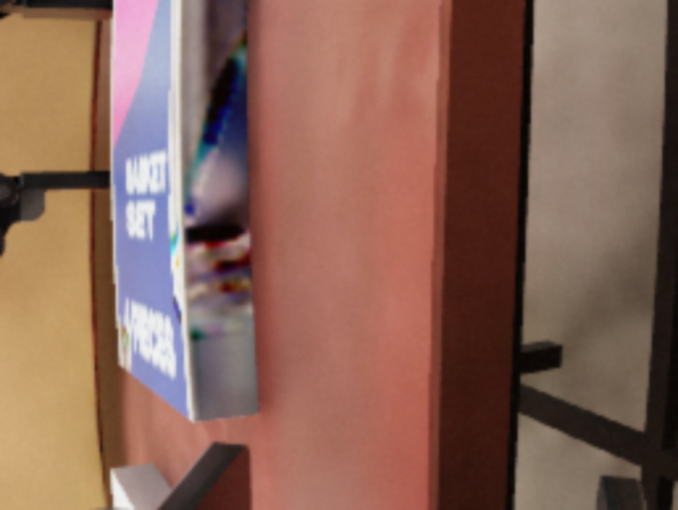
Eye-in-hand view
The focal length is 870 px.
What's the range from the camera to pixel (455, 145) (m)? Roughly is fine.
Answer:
Approx. 0.16 m.
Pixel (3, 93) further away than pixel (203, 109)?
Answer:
Yes.
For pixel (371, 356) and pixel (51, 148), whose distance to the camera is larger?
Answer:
Pixel (51, 148).
